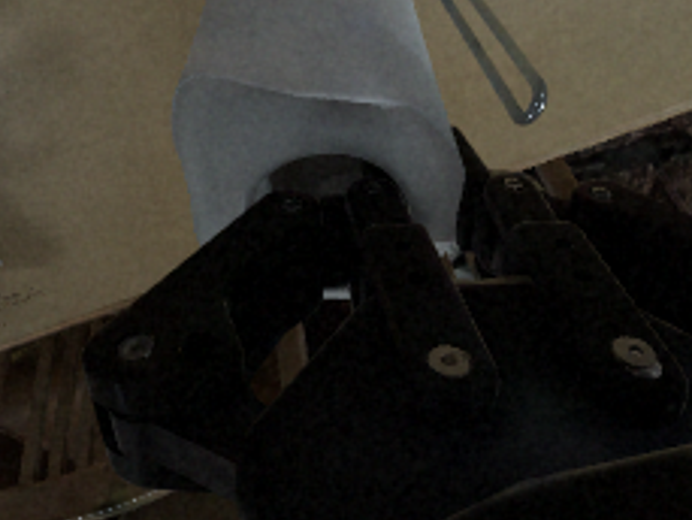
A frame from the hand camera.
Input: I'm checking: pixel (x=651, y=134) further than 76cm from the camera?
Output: yes
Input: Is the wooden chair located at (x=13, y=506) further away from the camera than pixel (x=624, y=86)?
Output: yes
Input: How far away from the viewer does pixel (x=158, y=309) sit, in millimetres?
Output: approx. 93mm
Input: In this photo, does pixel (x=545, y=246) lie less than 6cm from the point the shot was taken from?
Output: no
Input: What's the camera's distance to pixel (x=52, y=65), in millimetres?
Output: approx. 412mm
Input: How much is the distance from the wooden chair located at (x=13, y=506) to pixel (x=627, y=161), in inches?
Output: approx. 64.3in
